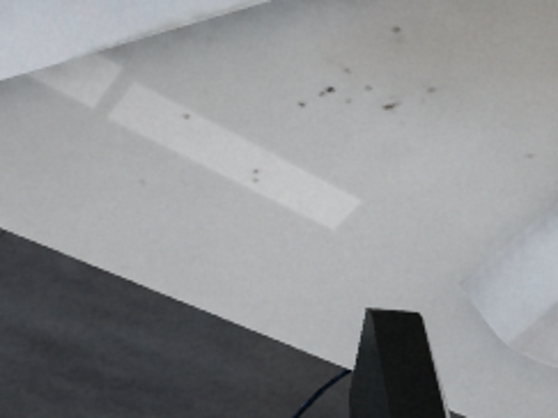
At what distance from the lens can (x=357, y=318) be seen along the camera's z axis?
22.3 cm

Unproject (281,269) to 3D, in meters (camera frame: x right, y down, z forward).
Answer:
(0.000, 0.014, 0.207)

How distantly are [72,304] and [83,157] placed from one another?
4.253 feet

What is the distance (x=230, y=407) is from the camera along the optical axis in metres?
1.68

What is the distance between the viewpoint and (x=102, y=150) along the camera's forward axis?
0.18 meters

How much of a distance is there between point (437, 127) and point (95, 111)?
67mm

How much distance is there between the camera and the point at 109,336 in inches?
58.88

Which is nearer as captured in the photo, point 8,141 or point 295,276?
point 8,141

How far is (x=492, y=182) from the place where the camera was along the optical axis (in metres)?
0.20

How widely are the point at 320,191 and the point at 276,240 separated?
0.01 m

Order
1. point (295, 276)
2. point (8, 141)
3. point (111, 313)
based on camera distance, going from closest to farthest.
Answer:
point (8, 141)
point (295, 276)
point (111, 313)

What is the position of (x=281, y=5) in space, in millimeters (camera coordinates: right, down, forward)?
(0, -35, 164)

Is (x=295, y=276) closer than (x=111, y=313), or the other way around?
(x=295, y=276)

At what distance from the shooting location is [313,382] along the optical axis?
5.475 ft

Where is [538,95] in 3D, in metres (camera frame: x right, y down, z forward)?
(0.050, -0.022, 0.187)

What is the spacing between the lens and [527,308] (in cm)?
22.3

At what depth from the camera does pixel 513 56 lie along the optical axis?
0.591 feet

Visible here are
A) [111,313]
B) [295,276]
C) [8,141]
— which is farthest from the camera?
[111,313]

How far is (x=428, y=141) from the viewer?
0.19 meters

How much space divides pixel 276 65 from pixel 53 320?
1.34 metres

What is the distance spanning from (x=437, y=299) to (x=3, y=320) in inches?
51.29

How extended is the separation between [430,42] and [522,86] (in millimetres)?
23
